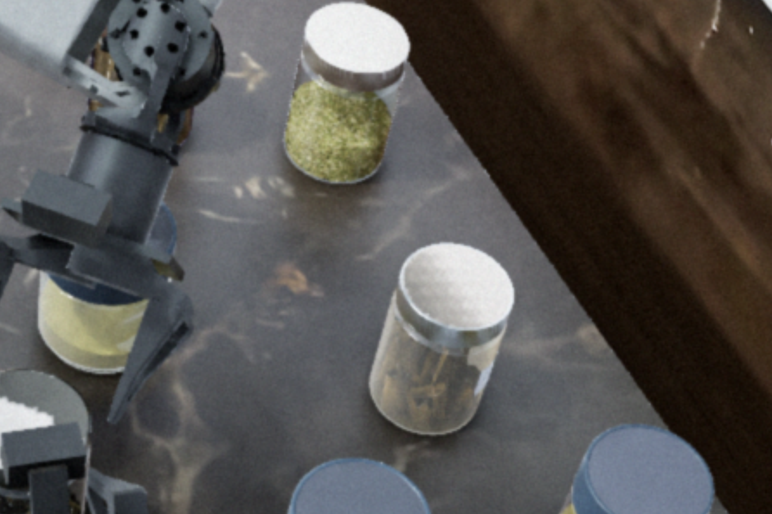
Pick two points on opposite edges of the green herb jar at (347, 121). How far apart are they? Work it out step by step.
Physical size ≈ 7.8 cm
Edges: (289, 107), (389, 132)
Size in pixels = √((389 − 289)² + (132 − 107)²) = 103 px
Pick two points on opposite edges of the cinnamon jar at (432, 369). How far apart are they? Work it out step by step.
Physical size ≈ 7.7 cm
Edges: (377, 352), (484, 385)
Size in pixels = √((484 − 377)² + (385 − 352)²) = 112 px
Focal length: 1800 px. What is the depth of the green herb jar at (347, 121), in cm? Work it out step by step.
Distance = focal length × physical size / size in pixels = 1800 × 7.8 / 103 = 136.3 cm
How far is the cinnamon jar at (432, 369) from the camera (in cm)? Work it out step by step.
Distance = focal length × physical size / size in pixels = 1800 × 7.7 / 112 = 123.8 cm
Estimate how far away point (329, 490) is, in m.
1.08
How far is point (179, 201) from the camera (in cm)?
134.3
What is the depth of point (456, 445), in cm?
126.0
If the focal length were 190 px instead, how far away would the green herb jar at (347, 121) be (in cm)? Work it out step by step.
Distance = focal length × physical size / size in pixels = 190 × 7.8 / 103 = 14.4 cm
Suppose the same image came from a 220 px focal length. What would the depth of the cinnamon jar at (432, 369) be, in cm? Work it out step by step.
Distance = focal length × physical size / size in pixels = 220 × 7.7 / 112 = 15.1 cm
